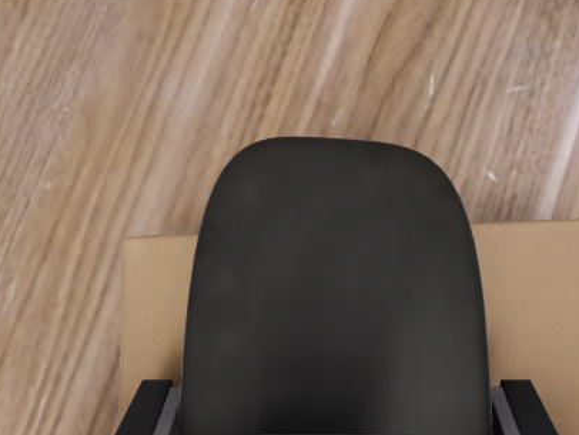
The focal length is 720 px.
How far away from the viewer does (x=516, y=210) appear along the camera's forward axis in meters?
0.286

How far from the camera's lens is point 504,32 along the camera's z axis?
305 millimetres

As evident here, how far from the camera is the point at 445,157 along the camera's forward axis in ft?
0.963

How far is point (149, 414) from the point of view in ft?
0.477

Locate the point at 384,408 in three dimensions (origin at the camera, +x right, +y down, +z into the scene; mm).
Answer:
(19, 37, 138)

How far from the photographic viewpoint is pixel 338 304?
0.144m

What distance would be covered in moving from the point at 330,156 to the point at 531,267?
75 millimetres

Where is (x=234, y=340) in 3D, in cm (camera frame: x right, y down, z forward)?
(-1.1, 2.5, 14.5)

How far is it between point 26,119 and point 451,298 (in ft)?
0.742

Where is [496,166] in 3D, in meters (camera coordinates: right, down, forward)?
(0.086, -0.021, 0.291)

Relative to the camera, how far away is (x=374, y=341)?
14.2cm

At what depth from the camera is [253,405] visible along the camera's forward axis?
141mm

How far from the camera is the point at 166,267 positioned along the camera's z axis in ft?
0.662

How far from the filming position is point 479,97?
0.980ft
